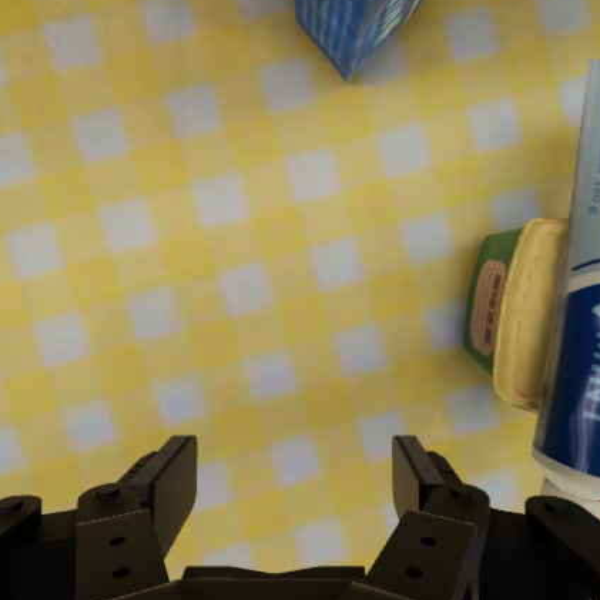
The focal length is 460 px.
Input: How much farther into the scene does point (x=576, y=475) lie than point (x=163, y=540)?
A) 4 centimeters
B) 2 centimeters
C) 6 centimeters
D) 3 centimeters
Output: C) 6 centimeters
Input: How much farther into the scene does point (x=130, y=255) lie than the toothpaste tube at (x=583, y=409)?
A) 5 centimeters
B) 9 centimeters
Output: B) 9 centimeters
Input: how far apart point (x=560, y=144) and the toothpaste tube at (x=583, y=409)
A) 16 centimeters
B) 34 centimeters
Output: A) 16 centimeters
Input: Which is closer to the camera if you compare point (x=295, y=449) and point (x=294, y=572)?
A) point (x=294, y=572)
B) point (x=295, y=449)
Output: A) point (x=294, y=572)
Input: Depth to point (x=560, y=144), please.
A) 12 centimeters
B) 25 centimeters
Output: B) 25 centimeters
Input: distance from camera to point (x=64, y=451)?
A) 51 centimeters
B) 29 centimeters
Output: B) 29 centimeters
